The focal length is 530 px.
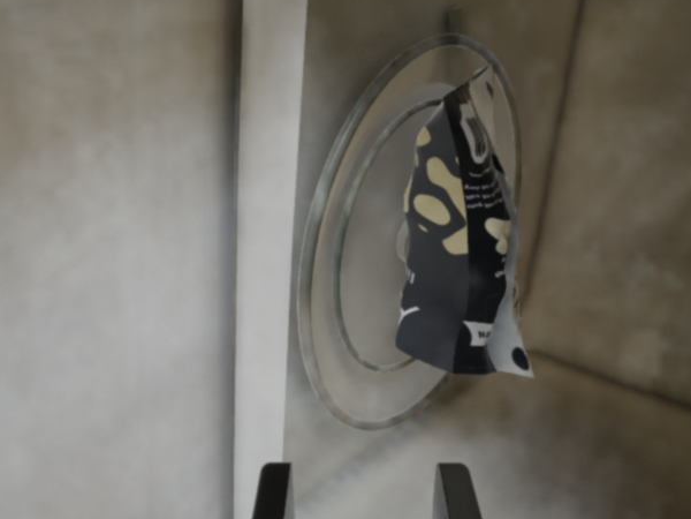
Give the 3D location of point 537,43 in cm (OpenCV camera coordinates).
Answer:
(14.7, -16.5, 40.9)

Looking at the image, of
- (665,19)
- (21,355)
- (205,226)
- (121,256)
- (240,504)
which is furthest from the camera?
(665,19)

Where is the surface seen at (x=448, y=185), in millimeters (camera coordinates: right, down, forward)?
(50, -36, 261)

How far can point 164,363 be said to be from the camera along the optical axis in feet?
0.92

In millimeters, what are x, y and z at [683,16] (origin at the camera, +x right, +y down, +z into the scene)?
(261, -187, 411)

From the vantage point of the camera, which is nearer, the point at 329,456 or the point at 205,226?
the point at 205,226

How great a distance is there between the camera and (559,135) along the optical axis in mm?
486

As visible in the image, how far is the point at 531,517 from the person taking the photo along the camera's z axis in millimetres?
326

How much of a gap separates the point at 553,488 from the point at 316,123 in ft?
0.92

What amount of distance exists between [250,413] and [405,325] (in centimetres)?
10.2

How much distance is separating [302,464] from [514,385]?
9.42 inches

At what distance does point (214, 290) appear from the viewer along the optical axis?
0.29 m

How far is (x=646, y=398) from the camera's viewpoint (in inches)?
18.41

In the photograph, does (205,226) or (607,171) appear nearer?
(205,226)

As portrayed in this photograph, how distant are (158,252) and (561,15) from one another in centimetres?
37.0

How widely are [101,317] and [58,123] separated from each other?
0.287 ft

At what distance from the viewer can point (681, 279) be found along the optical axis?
0.44 meters

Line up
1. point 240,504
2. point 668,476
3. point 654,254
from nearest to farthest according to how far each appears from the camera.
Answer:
point 240,504
point 668,476
point 654,254

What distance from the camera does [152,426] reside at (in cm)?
28.5

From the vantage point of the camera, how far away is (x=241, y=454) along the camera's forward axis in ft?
1.05

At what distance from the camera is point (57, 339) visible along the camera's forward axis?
23.3 cm

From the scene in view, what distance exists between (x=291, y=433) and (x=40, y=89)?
0.666 feet

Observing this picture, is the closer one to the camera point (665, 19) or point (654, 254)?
point (665, 19)
